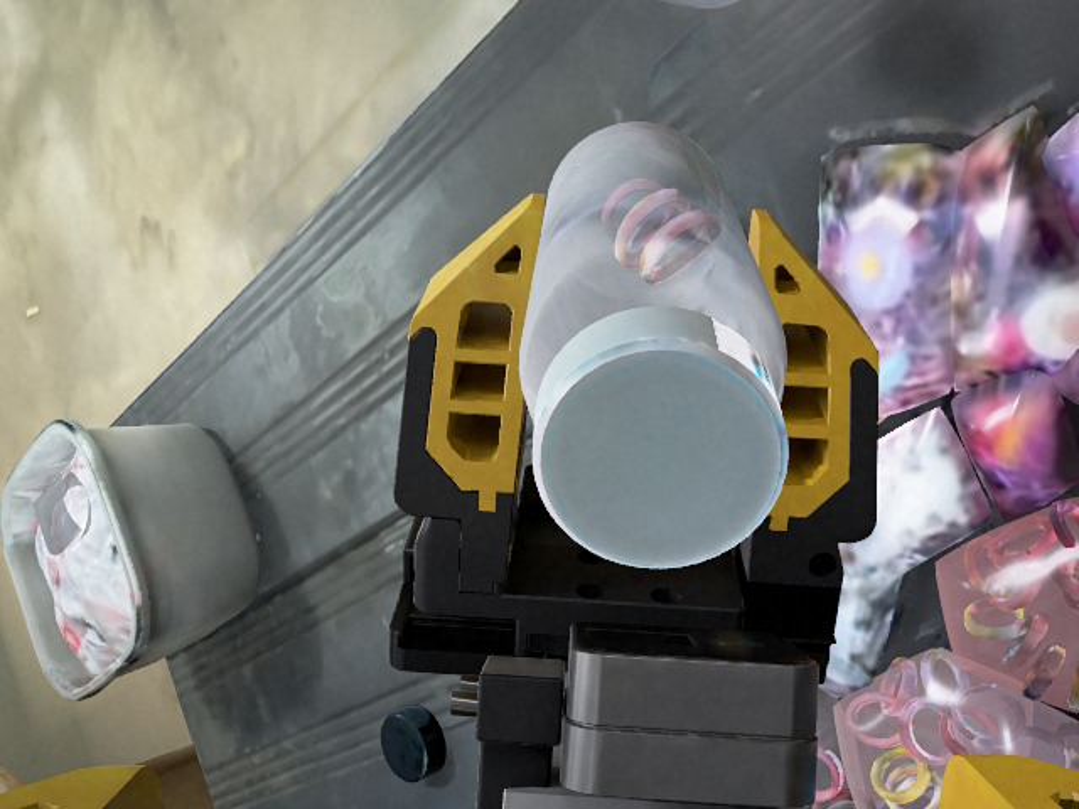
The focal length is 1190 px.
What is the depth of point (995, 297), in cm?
35.2
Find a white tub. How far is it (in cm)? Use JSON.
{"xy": [166, 504], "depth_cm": 65.5}
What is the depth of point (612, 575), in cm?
26.2
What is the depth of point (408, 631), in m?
0.268
